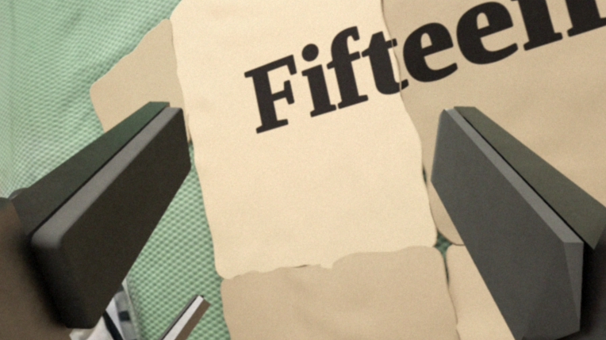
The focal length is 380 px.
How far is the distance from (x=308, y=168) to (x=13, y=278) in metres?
0.30

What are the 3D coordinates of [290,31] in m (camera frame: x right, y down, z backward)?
(-0.011, -0.124, -0.338)

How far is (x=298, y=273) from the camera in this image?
1.092ft

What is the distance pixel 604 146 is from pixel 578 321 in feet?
0.88

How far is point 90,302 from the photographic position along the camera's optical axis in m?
0.04

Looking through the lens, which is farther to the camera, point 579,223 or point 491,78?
point 491,78

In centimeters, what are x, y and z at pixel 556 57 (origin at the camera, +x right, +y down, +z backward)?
(17.1, -7.6, -25.5)

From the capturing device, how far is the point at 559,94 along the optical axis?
0.26 meters

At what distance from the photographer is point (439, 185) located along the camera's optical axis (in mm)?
75

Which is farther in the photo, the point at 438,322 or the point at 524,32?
the point at 438,322

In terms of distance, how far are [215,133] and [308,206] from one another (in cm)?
11.8

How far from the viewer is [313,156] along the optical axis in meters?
0.33

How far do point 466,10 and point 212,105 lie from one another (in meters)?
0.23

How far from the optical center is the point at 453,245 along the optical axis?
28.6 centimetres

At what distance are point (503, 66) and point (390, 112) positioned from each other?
0.277ft

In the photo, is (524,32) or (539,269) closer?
(539,269)

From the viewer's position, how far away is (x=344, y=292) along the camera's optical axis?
1.039 feet

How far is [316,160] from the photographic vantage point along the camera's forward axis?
32.8cm

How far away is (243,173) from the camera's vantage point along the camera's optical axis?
356 millimetres

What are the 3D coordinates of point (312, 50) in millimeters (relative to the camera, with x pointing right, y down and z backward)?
(8, -104, -330)

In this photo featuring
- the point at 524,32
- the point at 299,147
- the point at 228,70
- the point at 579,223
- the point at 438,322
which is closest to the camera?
the point at 579,223

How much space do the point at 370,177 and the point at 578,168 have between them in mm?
140

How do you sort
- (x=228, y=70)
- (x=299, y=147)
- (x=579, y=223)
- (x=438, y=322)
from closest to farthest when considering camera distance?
(x=579, y=223) < (x=438, y=322) < (x=299, y=147) < (x=228, y=70)
